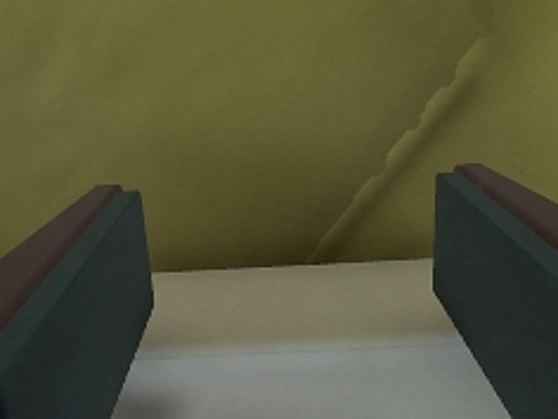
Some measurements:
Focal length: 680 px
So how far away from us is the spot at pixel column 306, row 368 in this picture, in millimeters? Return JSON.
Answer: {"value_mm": 93}
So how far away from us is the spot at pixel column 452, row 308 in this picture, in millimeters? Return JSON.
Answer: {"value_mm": 97}
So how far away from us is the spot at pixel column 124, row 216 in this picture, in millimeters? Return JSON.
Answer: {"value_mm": 92}
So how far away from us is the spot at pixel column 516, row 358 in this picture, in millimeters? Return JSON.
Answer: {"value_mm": 71}
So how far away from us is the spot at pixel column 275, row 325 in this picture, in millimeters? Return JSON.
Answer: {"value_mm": 110}
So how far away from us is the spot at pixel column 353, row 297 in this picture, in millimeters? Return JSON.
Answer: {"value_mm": 131}
